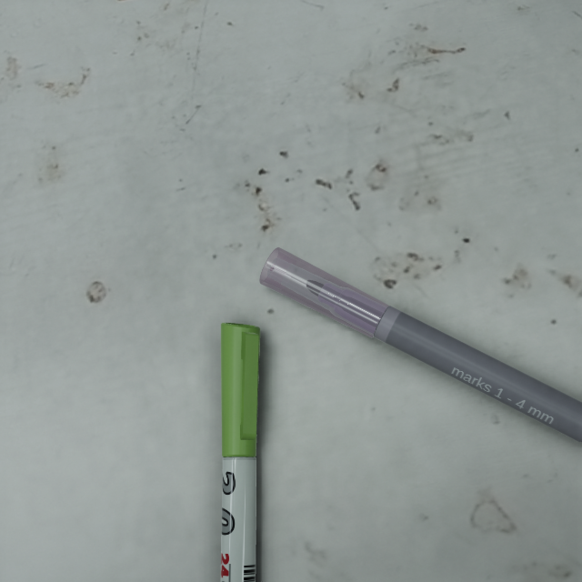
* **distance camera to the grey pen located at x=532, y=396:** 263 mm
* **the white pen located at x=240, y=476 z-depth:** 267 mm
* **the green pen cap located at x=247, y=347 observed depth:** 273 mm
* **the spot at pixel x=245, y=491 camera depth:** 267 mm
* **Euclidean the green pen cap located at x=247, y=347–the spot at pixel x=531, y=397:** 86 mm
